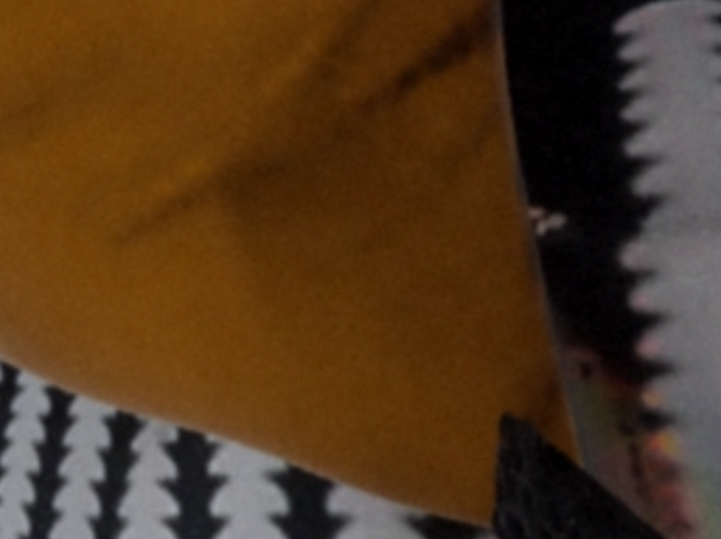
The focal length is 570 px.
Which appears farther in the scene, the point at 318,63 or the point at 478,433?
the point at 478,433

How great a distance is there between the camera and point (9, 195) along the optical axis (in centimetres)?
18.9

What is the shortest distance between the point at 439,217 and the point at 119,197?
0.102 meters

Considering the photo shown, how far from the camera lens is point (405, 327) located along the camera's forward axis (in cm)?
19.9

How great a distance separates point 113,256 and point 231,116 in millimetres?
71

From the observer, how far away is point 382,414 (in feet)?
0.697

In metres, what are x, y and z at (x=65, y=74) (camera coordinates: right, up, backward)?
(-0.090, 0.058, -0.155)

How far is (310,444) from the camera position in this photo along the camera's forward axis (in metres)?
0.228

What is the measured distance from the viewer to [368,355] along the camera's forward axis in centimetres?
20.1

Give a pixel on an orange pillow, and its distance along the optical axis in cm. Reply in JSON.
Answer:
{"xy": [161, 130], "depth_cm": 16.1}

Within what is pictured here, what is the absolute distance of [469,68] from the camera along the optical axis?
17.9cm

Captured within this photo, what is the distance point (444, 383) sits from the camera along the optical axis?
0.210 m

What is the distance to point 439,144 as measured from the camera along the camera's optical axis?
18.1 centimetres

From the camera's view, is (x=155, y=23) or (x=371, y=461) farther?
(x=371, y=461)

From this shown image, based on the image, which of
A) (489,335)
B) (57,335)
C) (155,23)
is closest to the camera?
(155,23)

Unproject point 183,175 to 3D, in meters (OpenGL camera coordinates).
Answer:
(-0.054, 0.028, -0.168)

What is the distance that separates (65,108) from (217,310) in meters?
0.083

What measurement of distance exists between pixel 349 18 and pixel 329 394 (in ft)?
0.402
